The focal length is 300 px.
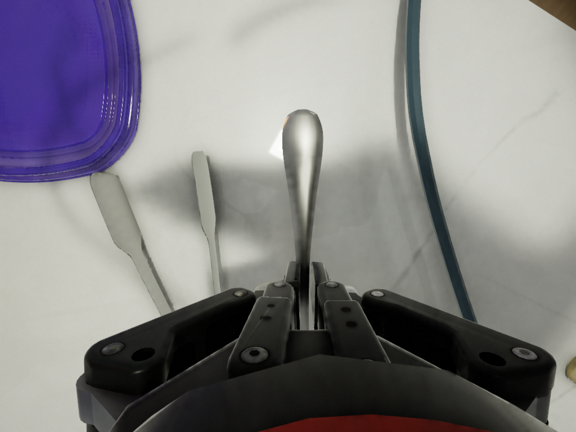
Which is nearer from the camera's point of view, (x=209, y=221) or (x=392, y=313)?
(x=392, y=313)

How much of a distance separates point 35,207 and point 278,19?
0.234 meters

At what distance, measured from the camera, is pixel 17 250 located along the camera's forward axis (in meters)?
0.240

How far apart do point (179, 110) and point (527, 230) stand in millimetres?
286

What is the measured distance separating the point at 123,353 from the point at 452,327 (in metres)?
0.093

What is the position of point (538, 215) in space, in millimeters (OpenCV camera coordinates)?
(196, 0, 238)

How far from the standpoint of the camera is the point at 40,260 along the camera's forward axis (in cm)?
24.1

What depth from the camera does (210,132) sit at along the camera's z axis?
22.9cm

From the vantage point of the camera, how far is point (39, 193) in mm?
234

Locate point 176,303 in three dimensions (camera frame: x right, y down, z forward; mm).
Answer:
(-90, 71, 246)

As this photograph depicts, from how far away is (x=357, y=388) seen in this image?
0.029 metres

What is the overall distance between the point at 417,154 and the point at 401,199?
0.046 metres

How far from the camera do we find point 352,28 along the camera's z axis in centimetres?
22.1

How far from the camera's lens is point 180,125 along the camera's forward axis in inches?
9.00

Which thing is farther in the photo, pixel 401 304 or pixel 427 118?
pixel 427 118

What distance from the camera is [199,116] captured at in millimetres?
228

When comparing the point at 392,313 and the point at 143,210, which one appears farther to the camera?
the point at 143,210
